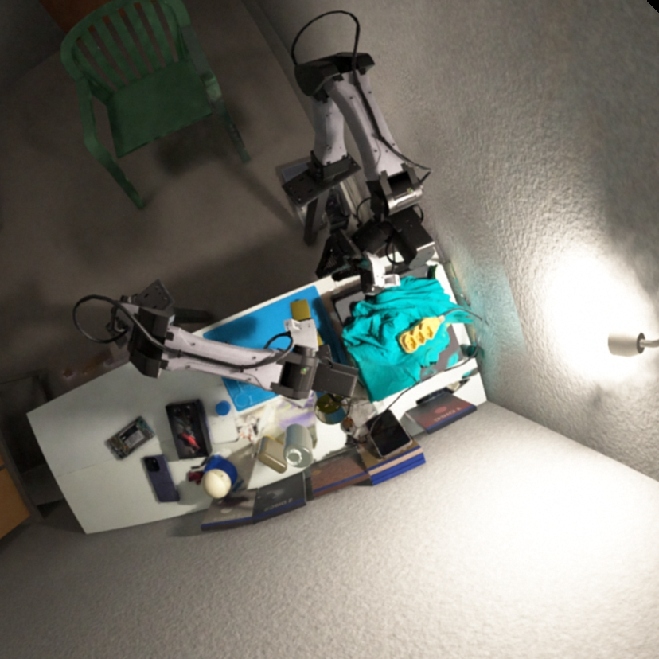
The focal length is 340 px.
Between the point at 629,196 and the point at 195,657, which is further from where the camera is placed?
the point at 195,657

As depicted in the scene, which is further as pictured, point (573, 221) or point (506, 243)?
point (506, 243)

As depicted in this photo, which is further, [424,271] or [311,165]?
[424,271]

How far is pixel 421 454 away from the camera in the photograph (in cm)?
72.5

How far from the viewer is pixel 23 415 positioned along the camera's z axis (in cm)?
132.5

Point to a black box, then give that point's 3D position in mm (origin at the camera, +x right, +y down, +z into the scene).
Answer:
(189,416), at (-371, 231, 820)

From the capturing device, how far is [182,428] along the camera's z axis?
2.684ft

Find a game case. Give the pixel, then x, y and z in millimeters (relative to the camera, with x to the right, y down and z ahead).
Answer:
[425,413], at (247, 211, 821)

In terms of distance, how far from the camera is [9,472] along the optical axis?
0.938 meters

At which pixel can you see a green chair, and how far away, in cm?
(153, 111), 111.0 cm

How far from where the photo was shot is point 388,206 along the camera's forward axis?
1.666 feet

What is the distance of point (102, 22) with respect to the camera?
0.725 m

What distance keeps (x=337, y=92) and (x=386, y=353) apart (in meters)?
0.541

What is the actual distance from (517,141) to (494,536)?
63.2 centimetres

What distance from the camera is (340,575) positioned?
1.504 ft

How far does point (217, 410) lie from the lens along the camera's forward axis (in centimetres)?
82.0

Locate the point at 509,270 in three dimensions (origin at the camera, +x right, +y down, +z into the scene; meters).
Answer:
(0.374, -0.124, 0.624)

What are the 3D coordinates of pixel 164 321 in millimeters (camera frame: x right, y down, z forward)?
(-229, -12, 430)

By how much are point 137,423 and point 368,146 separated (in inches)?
34.50

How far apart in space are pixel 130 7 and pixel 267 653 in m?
1.942

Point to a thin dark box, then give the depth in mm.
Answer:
(285, 500), 734 mm
